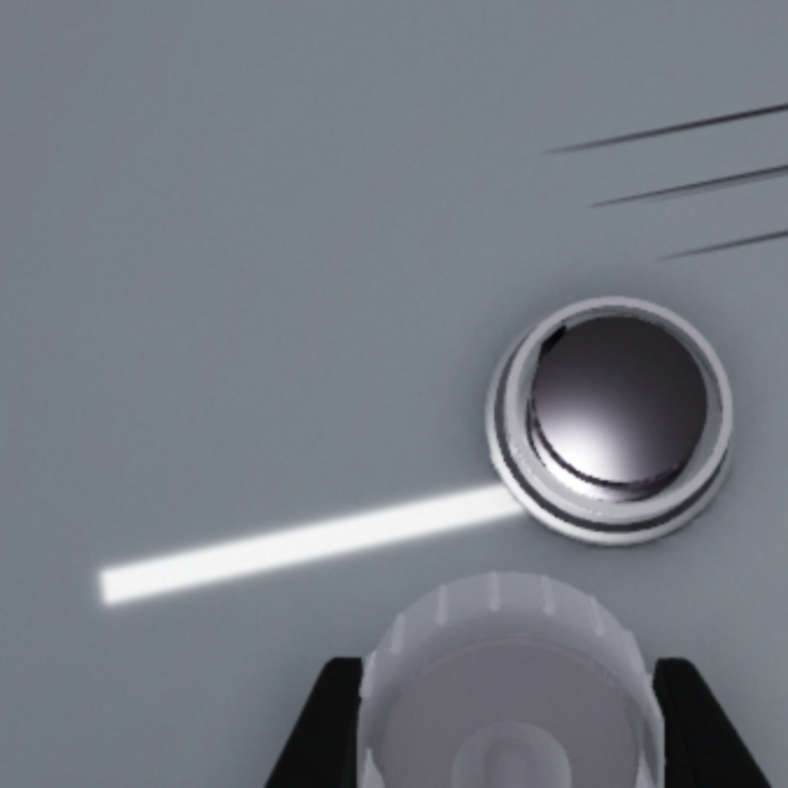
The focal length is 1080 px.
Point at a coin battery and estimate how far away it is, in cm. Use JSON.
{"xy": [639, 425], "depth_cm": 12.1}
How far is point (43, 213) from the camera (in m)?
0.137
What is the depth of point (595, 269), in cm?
13.6
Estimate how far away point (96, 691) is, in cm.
12.0
